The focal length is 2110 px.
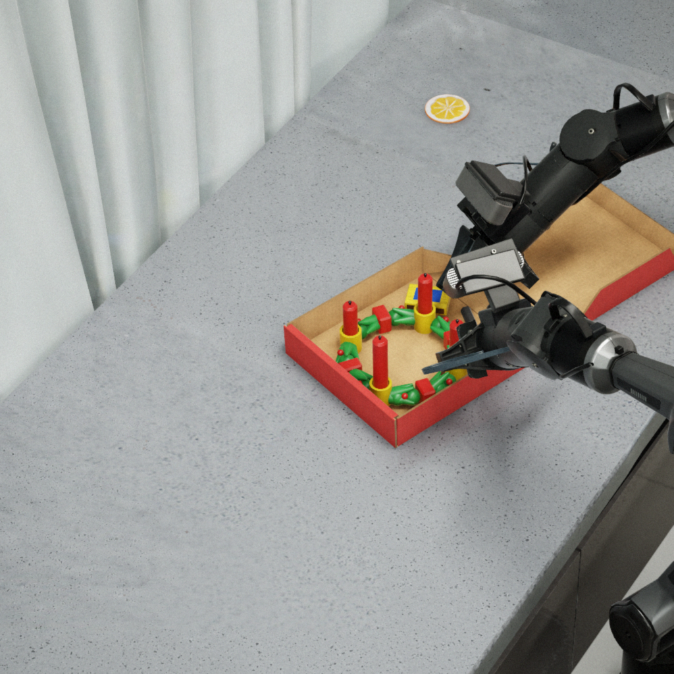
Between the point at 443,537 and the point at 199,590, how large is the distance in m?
0.252

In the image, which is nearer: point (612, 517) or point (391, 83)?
point (612, 517)

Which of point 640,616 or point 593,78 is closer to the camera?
point 640,616

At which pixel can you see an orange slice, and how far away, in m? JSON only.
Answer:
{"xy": [447, 105], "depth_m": 2.629}

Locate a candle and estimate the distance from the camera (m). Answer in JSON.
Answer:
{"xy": [425, 305], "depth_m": 2.312}

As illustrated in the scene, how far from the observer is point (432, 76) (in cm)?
267.9

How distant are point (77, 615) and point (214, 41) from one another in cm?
72.8

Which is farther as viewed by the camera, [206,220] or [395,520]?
[206,220]

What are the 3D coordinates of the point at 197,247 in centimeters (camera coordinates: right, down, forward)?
(-16.2, -10.4, 245.6)

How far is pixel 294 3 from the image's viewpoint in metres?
2.553

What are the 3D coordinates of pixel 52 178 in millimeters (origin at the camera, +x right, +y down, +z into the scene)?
(-301, -168, 2236)

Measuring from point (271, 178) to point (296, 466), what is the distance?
47.0 cm

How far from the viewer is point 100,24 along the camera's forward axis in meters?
2.232

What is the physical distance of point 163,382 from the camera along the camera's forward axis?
229.9 cm

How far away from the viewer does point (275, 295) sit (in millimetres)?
2393

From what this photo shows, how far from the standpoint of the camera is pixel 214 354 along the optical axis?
7.637ft

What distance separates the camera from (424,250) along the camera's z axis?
238.0cm

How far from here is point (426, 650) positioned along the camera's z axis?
6.653ft

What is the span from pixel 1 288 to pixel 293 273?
1.168ft
